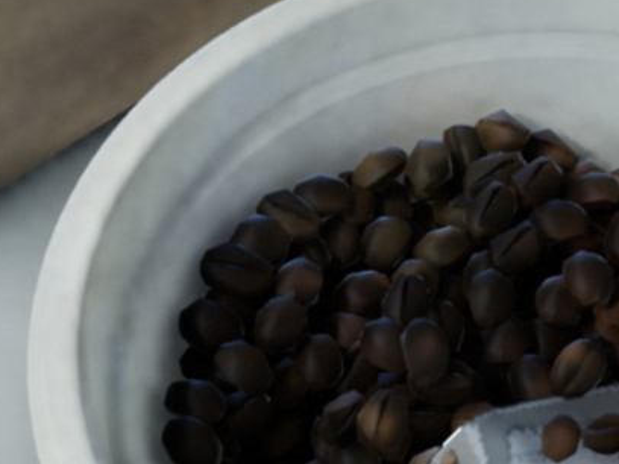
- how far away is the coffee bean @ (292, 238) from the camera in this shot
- ~39.7cm
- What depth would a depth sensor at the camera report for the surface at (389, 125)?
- ~41.2cm
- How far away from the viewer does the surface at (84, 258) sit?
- ~36.8cm
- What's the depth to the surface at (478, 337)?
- ~40.3cm
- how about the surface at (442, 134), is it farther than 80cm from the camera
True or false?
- false
